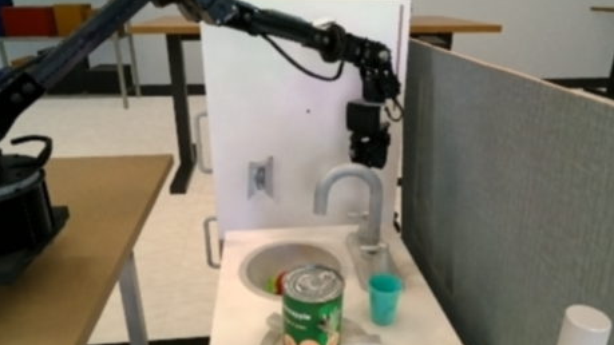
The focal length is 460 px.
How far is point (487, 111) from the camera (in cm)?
54.8
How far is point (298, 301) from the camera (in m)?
0.46
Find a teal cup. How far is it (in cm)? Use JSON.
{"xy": [384, 293], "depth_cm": 54.7}
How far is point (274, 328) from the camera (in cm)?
54.2
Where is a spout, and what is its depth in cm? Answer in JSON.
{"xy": [324, 191], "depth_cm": 63.7}
